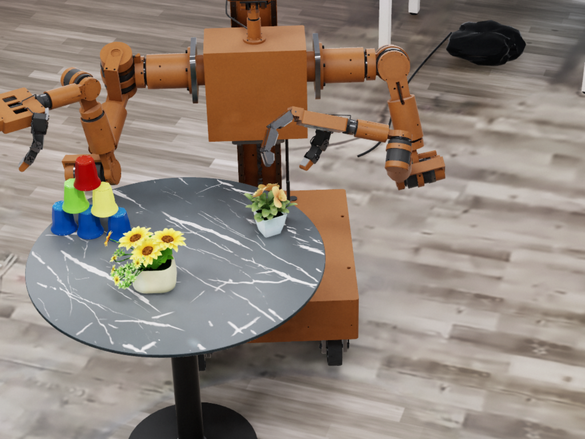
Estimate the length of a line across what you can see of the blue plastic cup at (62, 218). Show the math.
Actual span: about 6.0 cm
Opposite edges: (52, 218), (74, 218)
Apparent span = 74 - 52 = 22 px
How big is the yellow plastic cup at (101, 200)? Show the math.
Actual span: about 8.5 cm
Opposite edges: (97, 188), (107, 217)
Apparent span = sqrt((107 - 97)^2 + (217 - 188)^2) = 31 px
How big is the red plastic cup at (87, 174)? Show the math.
Actual span: about 9.6 cm
Opposite edges: (86, 190), (89, 155)
Apparent span = sqrt((89 - 86)^2 + (190 - 155)^2) = 35 px
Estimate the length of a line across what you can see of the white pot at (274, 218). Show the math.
Actual span: about 13.3 cm
Opposite edges: (259, 184), (283, 226)
Apparent span = sqrt((283 - 259)^2 + (226 - 184)^2) = 48 px
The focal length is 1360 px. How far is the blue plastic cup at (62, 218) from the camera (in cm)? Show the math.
Depth = focal length * actual span / apparent span = 1360 * 6.0 / 22 = 370.9 cm
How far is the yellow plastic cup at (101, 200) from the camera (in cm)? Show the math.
Depth = focal length * actual span / apparent span = 1360 * 8.5 / 31 = 372.9 cm
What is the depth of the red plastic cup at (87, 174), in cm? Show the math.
Depth = focal length * actual span / apparent span = 1360 * 9.6 / 35 = 373.0 cm
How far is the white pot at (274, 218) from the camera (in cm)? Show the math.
Depth = focal length * actual span / apparent span = 1360 * 13.3 / 48 = 376.8 cm
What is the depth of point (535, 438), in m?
4.087
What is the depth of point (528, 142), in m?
5.491
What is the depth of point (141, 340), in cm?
338.7
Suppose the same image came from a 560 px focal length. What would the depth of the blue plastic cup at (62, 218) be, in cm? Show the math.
Depth = focal length * actual span / apparent span = 560 * 6.0 / 22 = 152.7 cm
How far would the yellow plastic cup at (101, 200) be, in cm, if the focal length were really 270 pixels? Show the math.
Depth = focal length * actual span / apparent span = 270 * 8.5 / 31 = 74.0 cm
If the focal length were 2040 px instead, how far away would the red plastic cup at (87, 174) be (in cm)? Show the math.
Depth = focal length * actual span / apparent span = 2040 * 9.6 / 35 = 559.5 cm
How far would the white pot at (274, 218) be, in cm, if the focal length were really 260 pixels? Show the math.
Depth = focal length * actual span / apparent span = 260 * 13.3 / 48 = 72.0 cm
